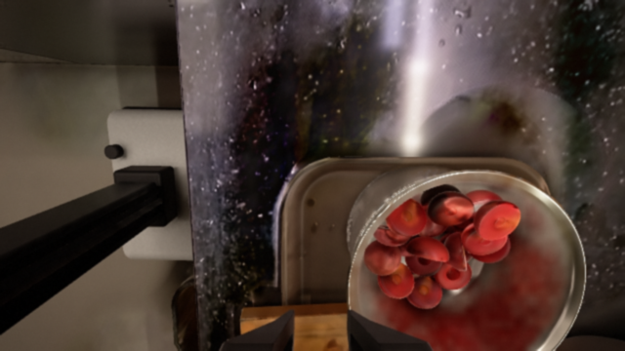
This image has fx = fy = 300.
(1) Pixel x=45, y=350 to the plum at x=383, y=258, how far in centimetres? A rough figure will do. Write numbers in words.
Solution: One hundred sixty-four centimetres
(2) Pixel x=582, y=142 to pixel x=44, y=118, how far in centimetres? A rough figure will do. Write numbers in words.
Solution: One hundred forty-one centimetres
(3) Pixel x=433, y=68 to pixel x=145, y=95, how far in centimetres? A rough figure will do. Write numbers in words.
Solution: One hundred one centimetres
